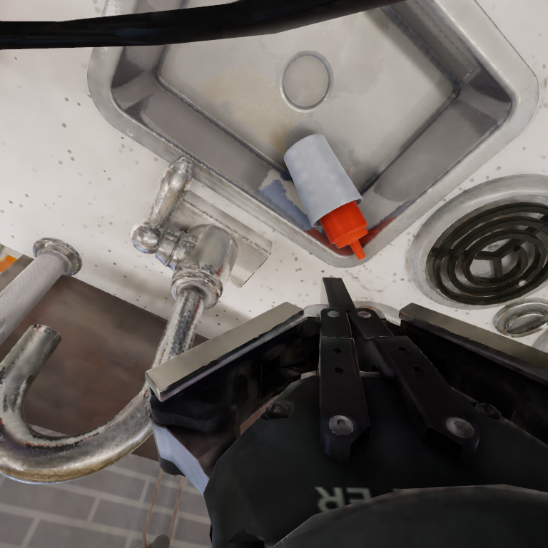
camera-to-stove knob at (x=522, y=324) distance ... 32.0 cm
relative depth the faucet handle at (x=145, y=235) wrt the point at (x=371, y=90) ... -3.7 cm
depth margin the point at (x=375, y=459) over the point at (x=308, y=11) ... 3.3 cm
